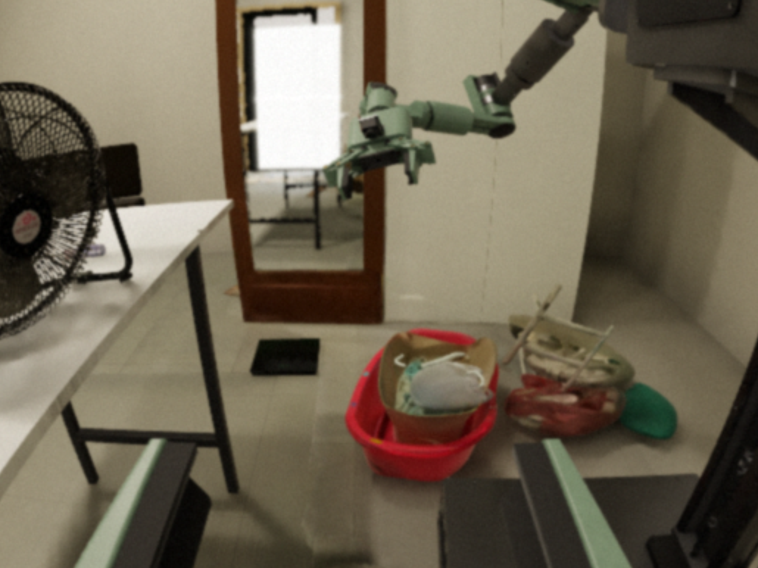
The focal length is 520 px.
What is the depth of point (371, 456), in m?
1.468
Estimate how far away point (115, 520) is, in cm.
9.5
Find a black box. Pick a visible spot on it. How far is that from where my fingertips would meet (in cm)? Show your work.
Where the fingertips would meet: at (355, 442), depth ≈ 13.7 cm
Black box: at (267, 364), depth ≈ 202.8 cm
Ahead = object depth - fingertip depth = 202.8 - 13.7 = 189.1 cm
Right of the fingertips ≈ -38.4 cm
Down from the fingertips ≈ 0.4 cm
Distance = sqrt(ahead^2 + right^2 + down^2) = sqrt(189.1^2 + (-38.4)^2 + 0.4^2) = 193.0 cm
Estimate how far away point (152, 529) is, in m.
0.095
